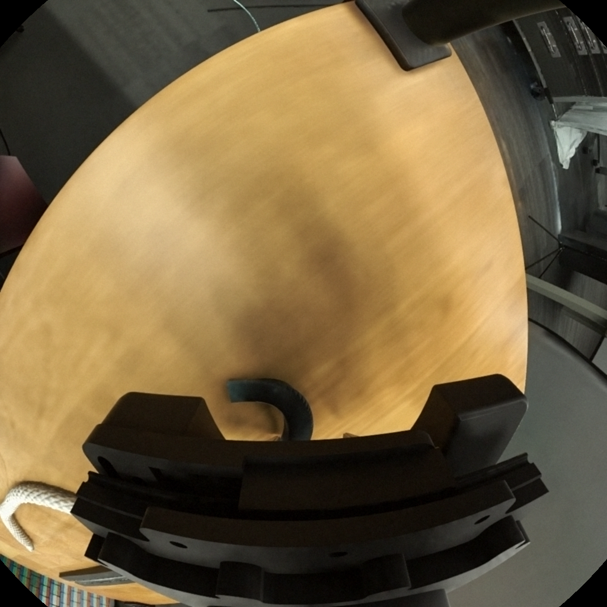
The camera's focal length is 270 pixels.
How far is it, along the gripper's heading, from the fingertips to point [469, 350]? 2.0 inches.
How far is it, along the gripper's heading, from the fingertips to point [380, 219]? 0.8 inches.
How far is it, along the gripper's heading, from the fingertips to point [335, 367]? 0.7 inches.
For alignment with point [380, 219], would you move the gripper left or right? Right.
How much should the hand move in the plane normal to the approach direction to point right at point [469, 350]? Right 5.0 inches; up 1.0 inches.
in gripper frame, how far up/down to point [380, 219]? Up 4.7 inches.
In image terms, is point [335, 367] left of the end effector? No.
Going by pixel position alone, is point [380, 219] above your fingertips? Yes.
